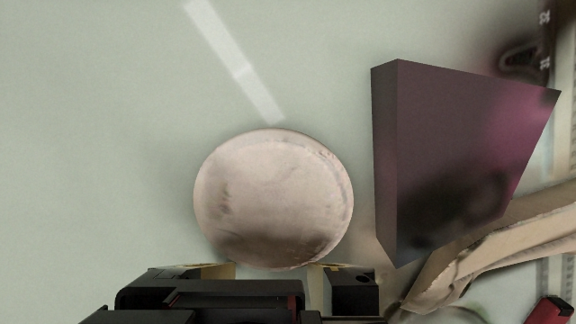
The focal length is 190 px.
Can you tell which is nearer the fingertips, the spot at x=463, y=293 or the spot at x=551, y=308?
The spot at x=463, y=293

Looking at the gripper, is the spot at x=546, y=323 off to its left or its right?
Right

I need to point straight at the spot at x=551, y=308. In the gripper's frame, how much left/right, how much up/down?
Right: 24.2 cm; down: 4.0 cm

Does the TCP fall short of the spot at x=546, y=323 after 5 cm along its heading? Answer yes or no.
No

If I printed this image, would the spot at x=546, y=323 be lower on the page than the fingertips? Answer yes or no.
Yes

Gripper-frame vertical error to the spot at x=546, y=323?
Down: 5.5 cm

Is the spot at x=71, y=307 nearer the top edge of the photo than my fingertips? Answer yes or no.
No

